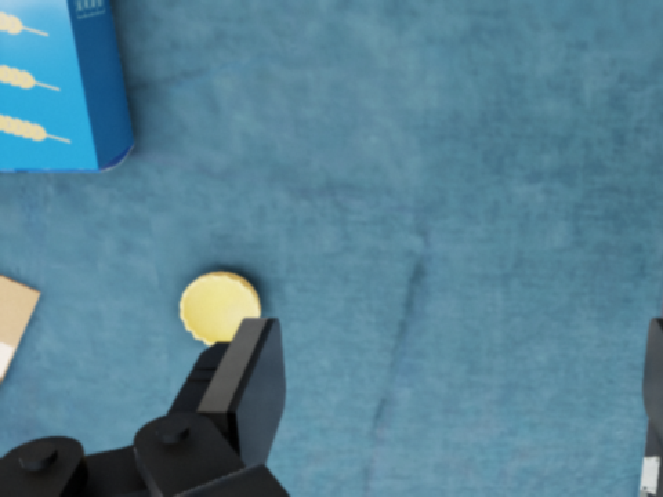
If I want the jaws centered on the spot at pixel <207, 84> vertically in the wrist view, how far up or down do I go?
up: 0.2 centimetres

The spot at pixel <207, 84> — how far ahead of the fingertips along the approach axis?
(A) 18.8 centimetres (B) 28.8 centimetres (C) 12.3 centimetres
B

How far are the pincers' tips from the spot at pixel <383, 395>?
(A) 18.1 centimetres (B) 67.4 centimetres (C) 35.0 centimetres
C

I need to know whether the spot at pixel <648, 276> is less than 25 centimetres from the hand's fingertips.
(A) Yes (B) No
B

How far do the fingertips need to slide left or right to match up with the spot at pixel <207, 84>?
(A) right: 13.3 centimetres (B) left: 13.3 centimetres
B

